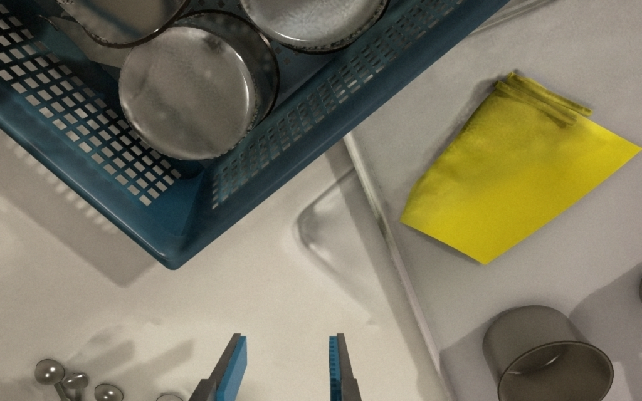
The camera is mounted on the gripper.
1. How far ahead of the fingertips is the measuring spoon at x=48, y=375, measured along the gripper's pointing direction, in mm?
Roughly 155 mm ahead of the tips.
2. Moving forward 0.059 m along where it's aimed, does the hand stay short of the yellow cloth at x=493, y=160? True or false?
true
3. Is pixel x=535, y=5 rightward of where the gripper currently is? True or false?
true
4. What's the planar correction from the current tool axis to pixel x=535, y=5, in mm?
You'd move 147 mm right and 187 mm up.
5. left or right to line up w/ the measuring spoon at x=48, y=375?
Hmm, left.
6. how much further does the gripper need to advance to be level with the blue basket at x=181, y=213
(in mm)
Estimated 73 mm.
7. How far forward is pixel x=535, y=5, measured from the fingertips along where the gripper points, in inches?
I'd say 3 in.
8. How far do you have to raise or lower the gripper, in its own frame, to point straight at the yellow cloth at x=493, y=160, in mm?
Go 92 mm up.
